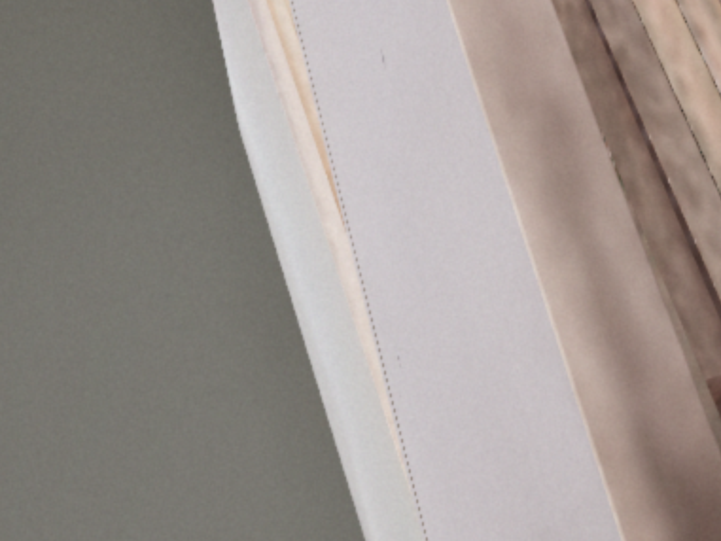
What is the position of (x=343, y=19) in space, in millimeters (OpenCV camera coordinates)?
(-5, -79, 457)

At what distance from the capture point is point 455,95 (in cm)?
26.9

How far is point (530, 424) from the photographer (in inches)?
10.23

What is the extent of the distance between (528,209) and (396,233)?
197 mm

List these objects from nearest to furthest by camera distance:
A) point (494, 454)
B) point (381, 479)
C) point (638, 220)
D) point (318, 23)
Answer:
point (494, 454)
point (318, 23)
point (638, 220)
point (381, 479)

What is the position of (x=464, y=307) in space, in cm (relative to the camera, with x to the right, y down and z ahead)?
(2.3, 0.8, 31.5)

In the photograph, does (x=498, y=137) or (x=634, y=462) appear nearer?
(x=634, y=462)

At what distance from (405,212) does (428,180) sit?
0.200 feet

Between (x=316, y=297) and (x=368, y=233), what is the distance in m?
1.023

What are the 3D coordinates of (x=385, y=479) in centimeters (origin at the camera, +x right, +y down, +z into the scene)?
(2.2, 19.1, 130.7)

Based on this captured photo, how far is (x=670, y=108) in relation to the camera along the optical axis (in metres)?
0.627

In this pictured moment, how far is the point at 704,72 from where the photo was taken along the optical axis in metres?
0.634

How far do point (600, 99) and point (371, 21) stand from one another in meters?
0.276

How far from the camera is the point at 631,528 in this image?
0.668 ft

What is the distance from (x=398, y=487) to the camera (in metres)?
1.198

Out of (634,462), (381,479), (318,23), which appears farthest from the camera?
(381,479)

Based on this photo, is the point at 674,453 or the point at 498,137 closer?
the point at 674,453

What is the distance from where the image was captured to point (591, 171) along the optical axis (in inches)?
9.30

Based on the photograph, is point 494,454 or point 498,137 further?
point 494,454

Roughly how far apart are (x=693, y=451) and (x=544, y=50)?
7.8cm

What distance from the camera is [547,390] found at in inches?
9.30

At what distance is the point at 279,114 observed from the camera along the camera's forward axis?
1398mm

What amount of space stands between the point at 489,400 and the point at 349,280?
914mm
